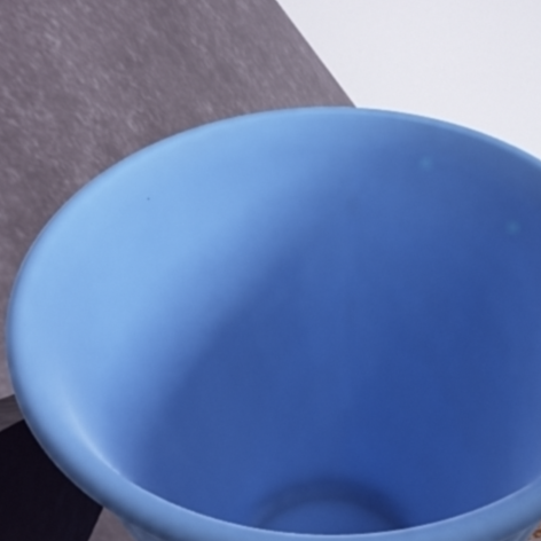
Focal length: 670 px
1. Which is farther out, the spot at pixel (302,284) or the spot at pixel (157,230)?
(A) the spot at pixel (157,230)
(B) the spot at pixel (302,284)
(B) the spot at pixel (302,284)
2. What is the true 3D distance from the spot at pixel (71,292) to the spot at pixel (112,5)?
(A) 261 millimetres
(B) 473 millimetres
(B) 473 millimetres
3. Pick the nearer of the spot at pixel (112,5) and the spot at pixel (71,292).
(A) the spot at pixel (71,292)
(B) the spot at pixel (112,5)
(A) the spot at pixel (71,292)
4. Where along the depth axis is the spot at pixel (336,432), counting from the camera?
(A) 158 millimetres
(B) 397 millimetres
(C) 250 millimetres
(A) 158 millimetres
